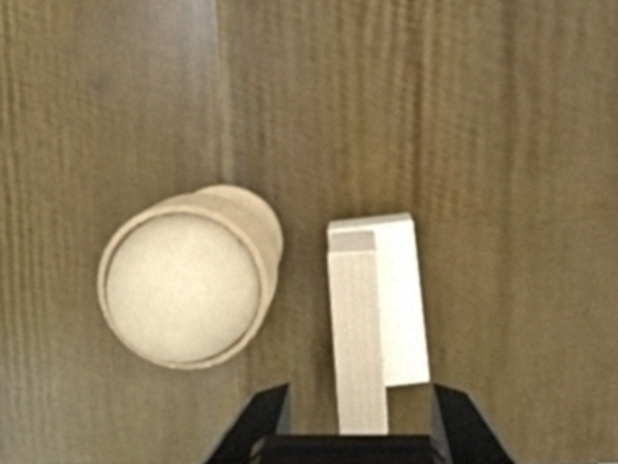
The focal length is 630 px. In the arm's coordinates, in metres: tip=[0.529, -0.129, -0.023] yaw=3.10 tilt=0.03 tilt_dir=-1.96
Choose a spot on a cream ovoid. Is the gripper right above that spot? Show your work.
Cream ovoid: pixel (177, 275)
Spot straight below the gripper: (356, 370)
Error right in the picture ≈ -0.046 m
Error up in the picture ≈ 0.039 m
Picture right, in the arm's axes = (cos(yaw), sin(yaw)) = (cos(3.10), sin(3.10)) = (-0.999, 0.042)
Picture up, in the arm's axes = (-sin(yaw), cos(yaw)) = (-0.042, -0.999)
Move = error right × picture right + error up × picture up = -0.046 × (-0.999, 0.042) + 0.039 × (-0.042, -0.999) = (0.044, -0.041) m
New position = tip + move = (0.529, -0.129) + (0.044, -0.041) = (0.573, -0.170) m
Distance to move = √(0.044² + (-0.041)²) = 0.060 m
Lined up (within 0.02 m)? 0.060 ≥ 0.02, so no
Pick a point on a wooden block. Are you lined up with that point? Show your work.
Wooden block: pixel (347, 269)
Spot straight below the gripper: (356, 370)
Error right in the picture ≈ -0.003 m
Error up in the picture ≈ 0.032 m
Picture right, in the arm's axes = (cos(yaw), sin(yaw)) = (cos(3.10), sin(3.10)) = (-0.999, 0.042)
Picture up, in the arm's axes = (-sin(yaw), cos(yaw)) = (-0.042, -0.999)
Move = error right × picture right + error up × picture up = -0.003 × (-0.999, 0.042) + 0.032 × (-0.042, -0.999) = (0.002, -0.032) m
New position = tip + move = (0.529, -0.129) + (0.002, -0.032) = (0.531, -0.161) m
Distance to move = √(0.002² + (-0.032)²) = 0.032 m
Lined up (within 0.02 m)? 0.032 ≥ 0.02, so no
